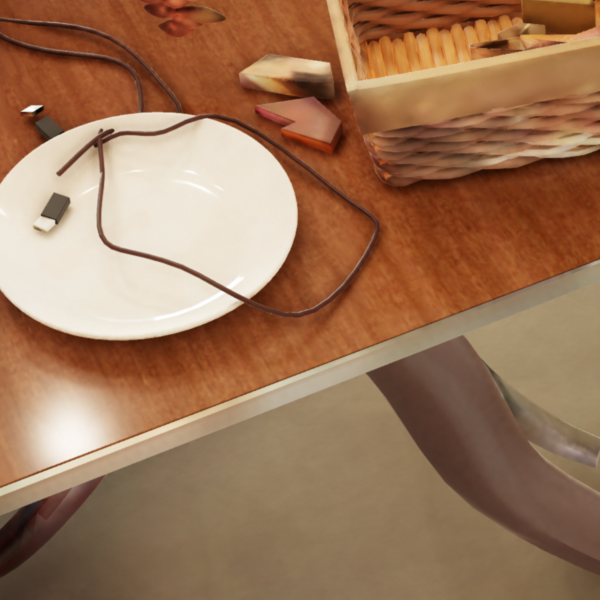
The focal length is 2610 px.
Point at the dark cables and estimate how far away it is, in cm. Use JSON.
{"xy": [90, 56], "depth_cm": 198.8}
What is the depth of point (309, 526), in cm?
263.1
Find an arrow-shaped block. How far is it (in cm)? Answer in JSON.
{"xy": [294, 114], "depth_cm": 191.5}
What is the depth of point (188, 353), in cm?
178.0
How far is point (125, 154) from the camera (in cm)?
189.7
